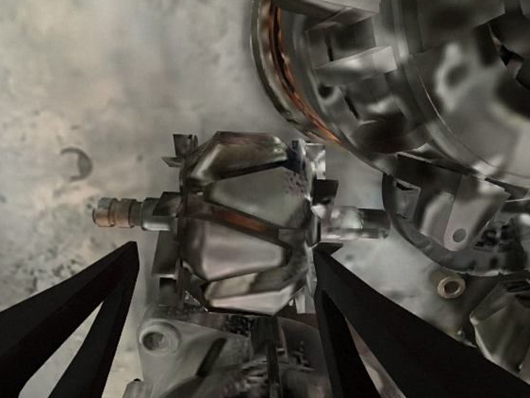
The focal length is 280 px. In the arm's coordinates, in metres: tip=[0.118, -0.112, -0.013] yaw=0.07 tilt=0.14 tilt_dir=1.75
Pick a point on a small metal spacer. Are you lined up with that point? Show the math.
Small metal spacer: at (442, 282)
Going straight down, the gripper lands at: (225, 247)
Gap right in the picture ≈ 0.141 m
Gap up in the picture ≈ -0.056 m
Picture right, in the arm's axes = (cos(yaw), sin(yaw)) = (cos(0.07), sin(0.07)) = (0.998, 0.070)
Picture up, in the arm's axes = (-sin(yaw), cos(yaw)) = (-0.070, 0.998)
Move = gap right · picture right + gap up · picture up = 0.141 · (0.998, 0.070) + (-0.056) · (-0.070, 0.998) = (0.145, -0.046) m
Goal = tip + move = (0.118, -0.112) + (0.145, -0.046) = (0.263, -0.158) m
Distance to move = √(0.145² + (-0.046)²) = 0.152 m
Lined up (within 0.02 m)? 0.152 ≥ 0.02, so no
